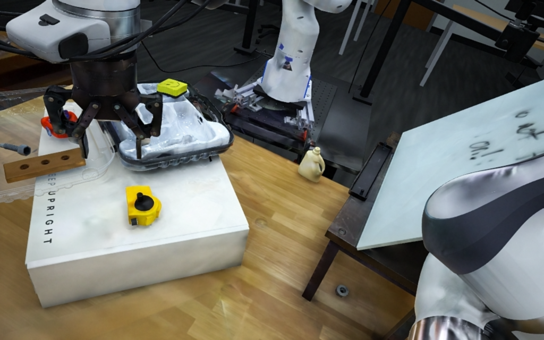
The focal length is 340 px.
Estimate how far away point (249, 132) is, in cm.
102.9
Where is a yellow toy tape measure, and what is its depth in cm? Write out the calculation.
Location: (142, 203)
Edges: (142, 185), (146, 225)
Size in the image = sqrt((146 - 142)**2 + (225 - 185)**2) = 40 px
Actual size ~ 6.7 cm
Depth = focal length * actual size / size in the image = 340 * 6.7 / 40 = 57.0 cm
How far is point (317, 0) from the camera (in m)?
0.86
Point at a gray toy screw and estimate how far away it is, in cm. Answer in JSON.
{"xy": [26, 149], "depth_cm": 60.6}
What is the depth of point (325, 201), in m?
0.87
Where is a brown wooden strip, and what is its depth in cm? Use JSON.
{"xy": [58, 164], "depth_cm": 58.6}
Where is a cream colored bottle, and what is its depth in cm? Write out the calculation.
Location: (314, 171)
Edges: (302, 160), (323, 172)
Size in the image = sqrt((323 - 302)**2 + (172 - 160)**2) = 24 px
Actual size ~ 6.2 cm
Depth = focal length * actual size / size in the image = 340 * 6.2 / 24 = 87.8 cm
